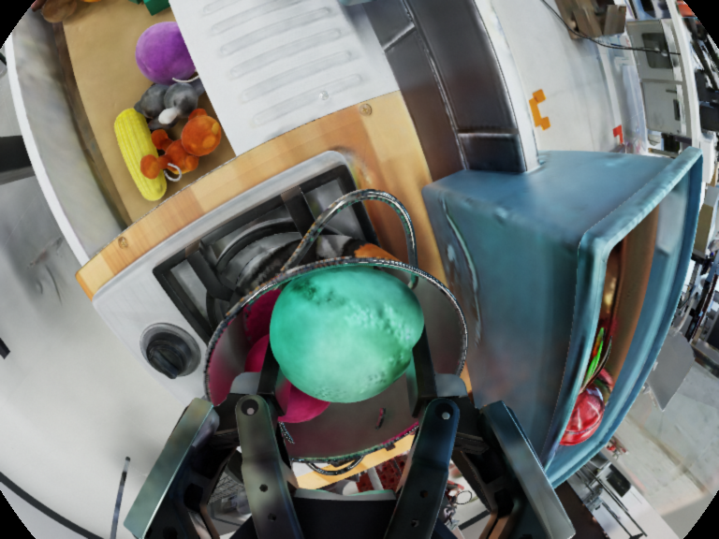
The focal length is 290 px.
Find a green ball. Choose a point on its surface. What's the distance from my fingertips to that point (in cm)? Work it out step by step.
Where the fingertips would meet: at (349, 332), depth ≈ 13.3 cm
Green ball: at (320, 352), depth ≈ 9.3 cm
Ahead = object depth − fingertip depth = 9.3 − 13.3 = -4.0 cm
Right of the fingertips ≈ -0.8 cm
Down from the fingertips ≈ -0.2 cm
Total distance = √(ahead² + right² + down²) = √((-4.0)² + (-0.8)² + (-0.2)²) = 4.1 cm
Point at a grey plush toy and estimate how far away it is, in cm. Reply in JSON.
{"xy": [160, 108], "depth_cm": 18.1}
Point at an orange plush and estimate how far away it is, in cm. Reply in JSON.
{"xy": [197, 138], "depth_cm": 18.8}
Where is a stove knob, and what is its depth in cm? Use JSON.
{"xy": [169, 355], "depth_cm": 16.7}
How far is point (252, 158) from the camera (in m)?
0.17
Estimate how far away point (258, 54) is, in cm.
14.0
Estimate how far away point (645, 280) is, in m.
0.10
